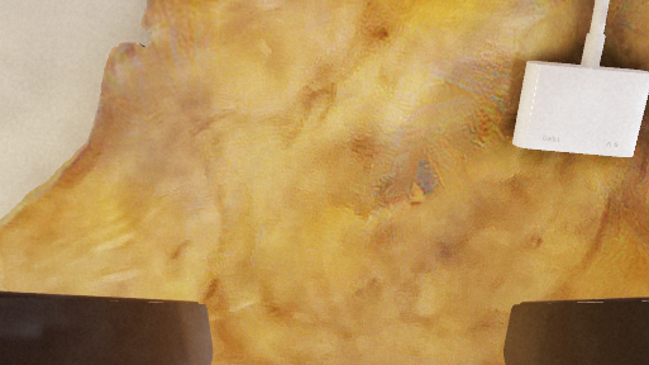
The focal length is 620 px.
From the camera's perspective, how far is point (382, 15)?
18.3cm

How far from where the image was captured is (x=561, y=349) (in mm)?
80

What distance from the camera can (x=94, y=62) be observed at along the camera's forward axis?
0.202m

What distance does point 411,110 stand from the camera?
0.198 m

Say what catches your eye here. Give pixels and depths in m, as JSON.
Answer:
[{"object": "white adapter", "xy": [580, 91], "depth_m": 0.188}]

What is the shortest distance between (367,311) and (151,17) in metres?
0.114

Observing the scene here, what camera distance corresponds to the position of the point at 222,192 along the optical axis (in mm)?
190

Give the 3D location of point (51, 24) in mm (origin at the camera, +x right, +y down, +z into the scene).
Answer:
(-86, -49, 199)

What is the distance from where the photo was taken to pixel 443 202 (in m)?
0.207

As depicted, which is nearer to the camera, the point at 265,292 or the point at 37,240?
the point at 37,240

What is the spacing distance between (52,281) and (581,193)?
166mm

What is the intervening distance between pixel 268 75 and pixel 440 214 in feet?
0.245

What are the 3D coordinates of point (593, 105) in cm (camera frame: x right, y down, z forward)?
(8.2, -2.3, 18.9)

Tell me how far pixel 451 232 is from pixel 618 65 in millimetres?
75

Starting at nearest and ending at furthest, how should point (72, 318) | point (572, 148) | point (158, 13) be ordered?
point (72, 318) < point (158, 13) < point (572, 148)

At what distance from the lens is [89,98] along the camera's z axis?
0.203 metres

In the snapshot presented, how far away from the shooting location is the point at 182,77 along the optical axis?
0.166 meters

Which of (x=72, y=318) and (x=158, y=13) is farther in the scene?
(x=158, y=13)
